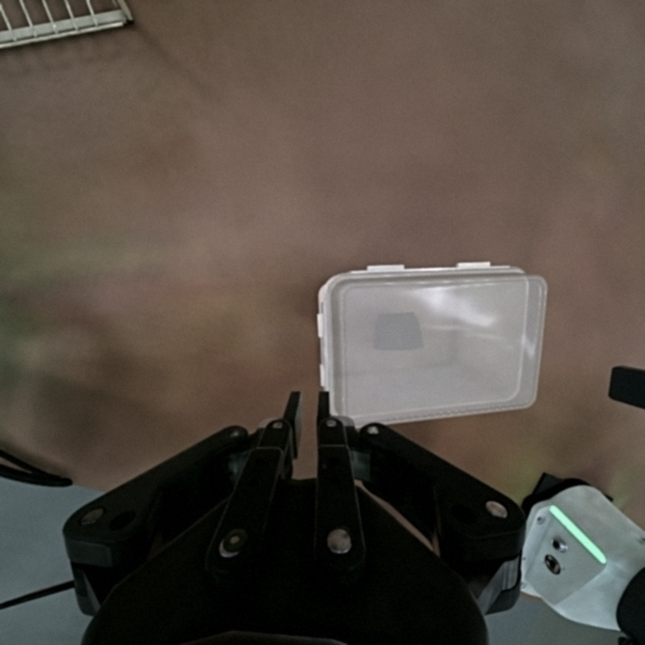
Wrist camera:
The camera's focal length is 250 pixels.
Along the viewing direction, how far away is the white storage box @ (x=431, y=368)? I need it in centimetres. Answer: Maybe 23.1 cm.
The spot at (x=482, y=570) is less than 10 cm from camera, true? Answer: Yes
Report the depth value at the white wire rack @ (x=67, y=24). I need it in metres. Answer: It's 0.255 m away.
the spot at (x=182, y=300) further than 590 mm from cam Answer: No
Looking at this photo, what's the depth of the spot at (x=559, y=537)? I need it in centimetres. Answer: The camera is 40.3 cm from the spot at (x=559, y=537).
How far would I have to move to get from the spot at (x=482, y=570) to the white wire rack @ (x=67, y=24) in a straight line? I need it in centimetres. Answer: My estimate is 51.3 cm.
